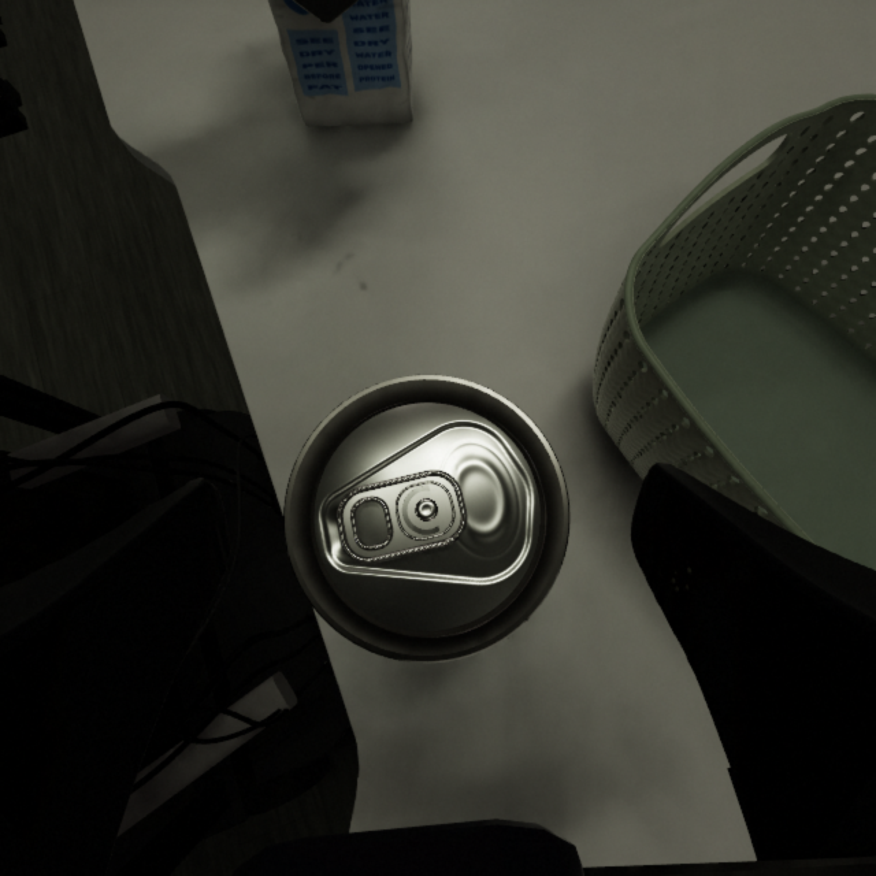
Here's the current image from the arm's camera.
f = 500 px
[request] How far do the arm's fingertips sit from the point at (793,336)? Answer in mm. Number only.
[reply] 237
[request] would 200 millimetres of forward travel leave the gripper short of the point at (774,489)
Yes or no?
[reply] No.
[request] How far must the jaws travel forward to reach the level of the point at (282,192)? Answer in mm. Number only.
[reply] 217
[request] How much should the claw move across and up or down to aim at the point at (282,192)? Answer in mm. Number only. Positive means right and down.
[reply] [-82, -63]
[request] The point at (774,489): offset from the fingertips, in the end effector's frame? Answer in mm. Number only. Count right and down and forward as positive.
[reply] [163, 61, 97]
